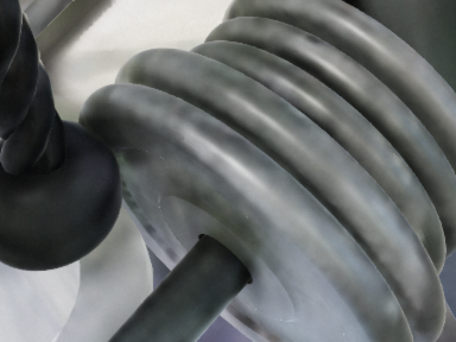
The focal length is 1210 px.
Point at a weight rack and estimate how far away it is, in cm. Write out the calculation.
Location: (172, 306)
Endpoints: (158, 286), (206, 330)
Span in pixels = √((206 - 158)² + (330 - 286)²) = 65 px
Physical span ≈ 2.5 cm
Distance from the camera = focal length × physical span / span in pixels = 1210 × 2.5 / 65 = 46.5 cm
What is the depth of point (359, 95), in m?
0.43
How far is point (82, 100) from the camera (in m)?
1.04
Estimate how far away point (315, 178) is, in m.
0.41
